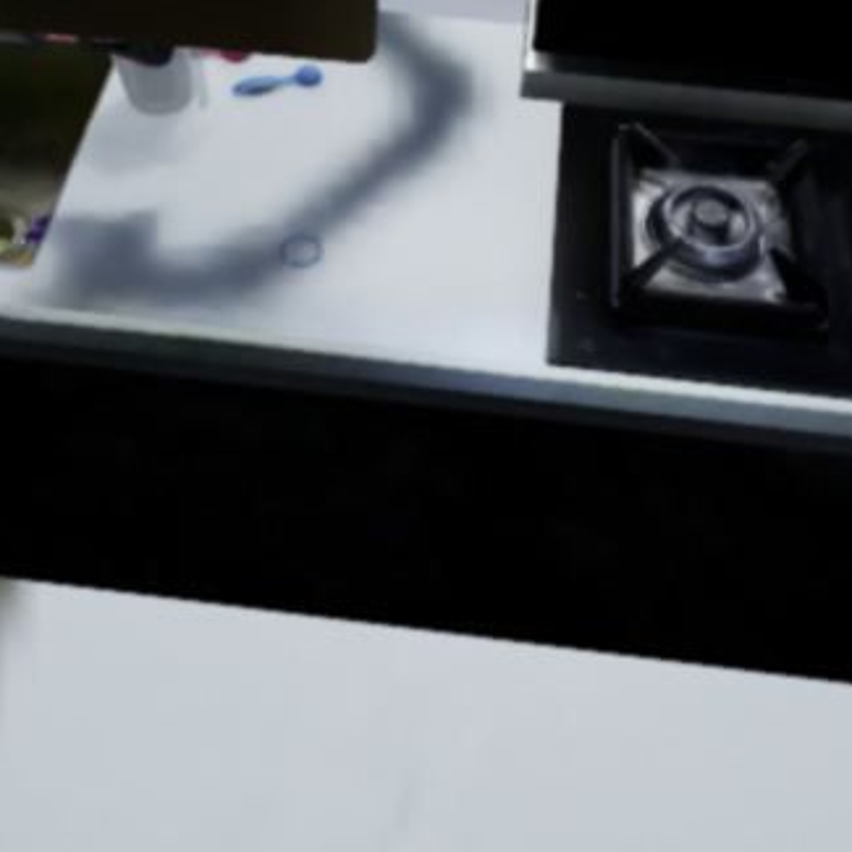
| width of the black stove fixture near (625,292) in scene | 22.1 centimetres. |
